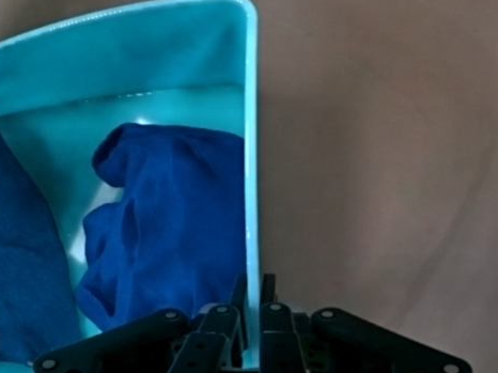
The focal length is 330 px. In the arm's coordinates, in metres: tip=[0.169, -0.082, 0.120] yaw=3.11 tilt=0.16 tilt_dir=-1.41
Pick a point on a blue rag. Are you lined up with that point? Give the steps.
Blue rag: pixel (11, 293)
Where the gripper would land: (267, 265)
Error right in the picture: about -0.197 m
Error up in the picture: about -0.023 m
Picture right, in the arm's axes = (cos(yaw), sin(yaw)) = (cos(3.11), sin(3.11)) = (-1.000, 0.032)
Picture up, in the arm's axes = (-sin(yaw), cos(yaw)) = (-0.032, -1.000)
Move = error right * picture right + error up * picture up = -0.197 * (-1.000, 0.032) + (-0.023) * (-0.032, -1.000) = (0.198, 0.017) m
Goal = tip + move = (0.169, -0.082) + (0.198, 0.017) = (0.367, -0.065) m
Length of the move = sqrt(0.198^2 + 0.017^2) = 0.199 m
Lined up (within 0.02 m)? 0.199 >= 0.02, so no
